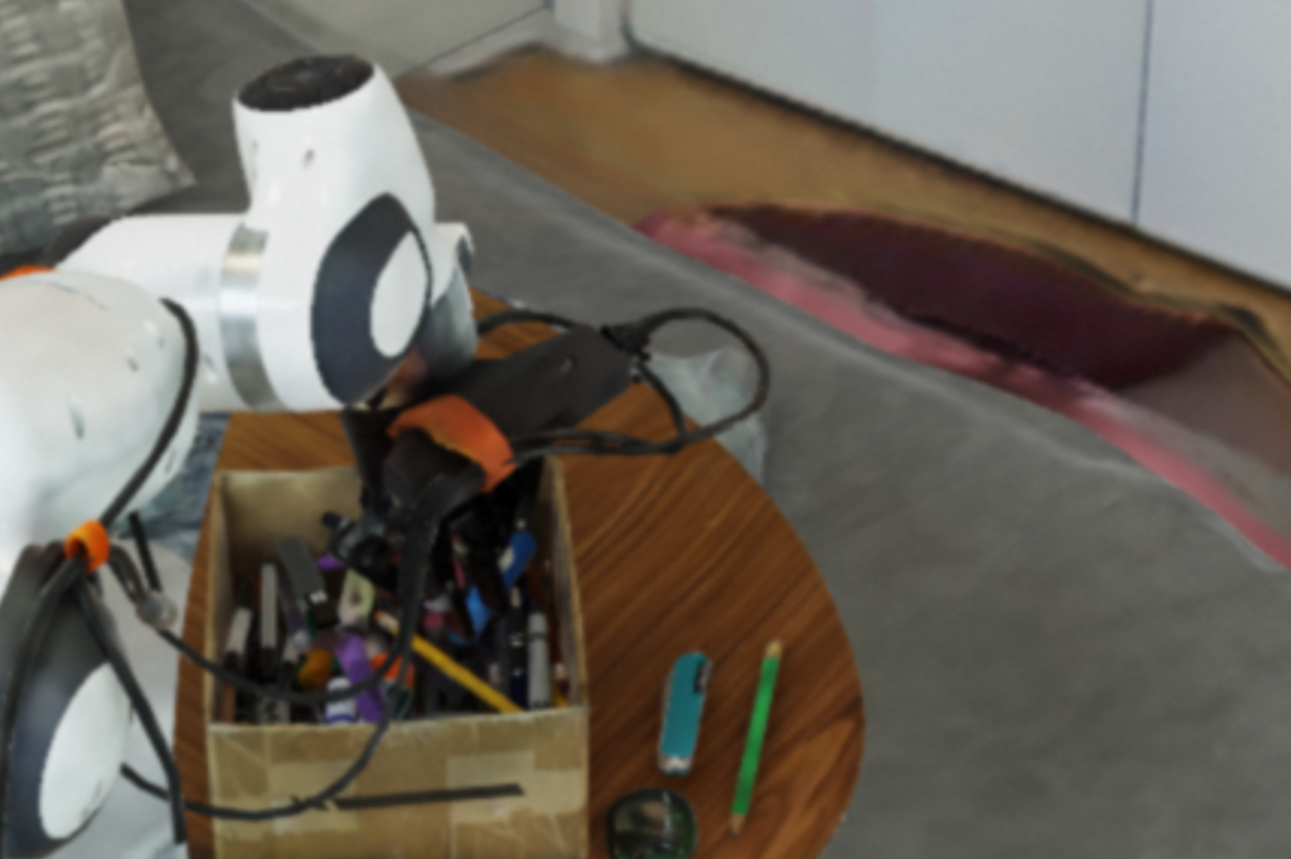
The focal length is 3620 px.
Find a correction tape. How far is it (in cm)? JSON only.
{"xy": [631, 815], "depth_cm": 195.8}
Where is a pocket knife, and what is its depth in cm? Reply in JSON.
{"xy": [692, 694], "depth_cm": 204.3}
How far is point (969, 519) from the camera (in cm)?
298.1
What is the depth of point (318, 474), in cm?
207.5
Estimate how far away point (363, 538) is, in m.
1.88
